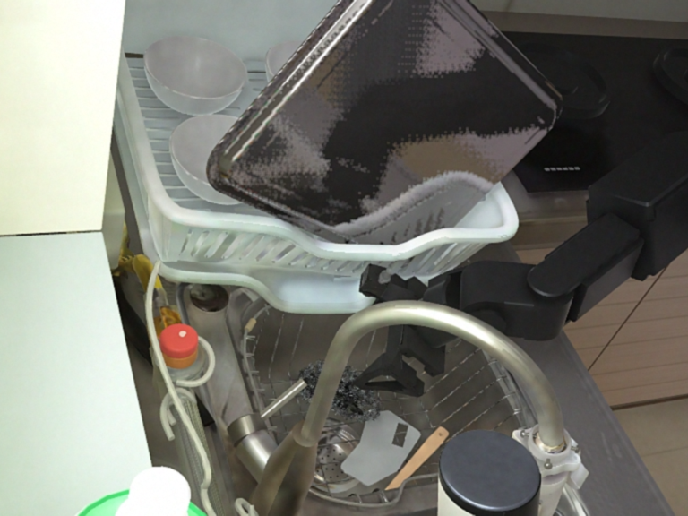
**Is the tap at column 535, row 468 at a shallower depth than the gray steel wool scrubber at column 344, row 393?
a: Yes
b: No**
a: Yes

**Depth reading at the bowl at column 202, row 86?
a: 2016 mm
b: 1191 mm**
b: 1191 mm

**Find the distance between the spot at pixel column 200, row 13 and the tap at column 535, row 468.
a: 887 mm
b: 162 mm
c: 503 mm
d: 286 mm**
a: 887 mm

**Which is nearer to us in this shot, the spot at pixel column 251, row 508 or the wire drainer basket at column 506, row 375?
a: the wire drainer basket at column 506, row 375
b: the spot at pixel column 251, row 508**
b: the spot at pixel column 251, row 508

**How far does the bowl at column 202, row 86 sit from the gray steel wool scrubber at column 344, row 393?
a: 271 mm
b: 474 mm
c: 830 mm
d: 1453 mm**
b: 474 mm

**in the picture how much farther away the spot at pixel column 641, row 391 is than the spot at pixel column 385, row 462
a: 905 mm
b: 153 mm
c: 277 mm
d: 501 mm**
a: 905 mm

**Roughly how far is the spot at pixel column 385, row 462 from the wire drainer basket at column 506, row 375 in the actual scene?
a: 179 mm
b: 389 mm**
a: 179 mm

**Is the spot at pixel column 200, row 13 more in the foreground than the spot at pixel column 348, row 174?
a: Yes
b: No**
b: No

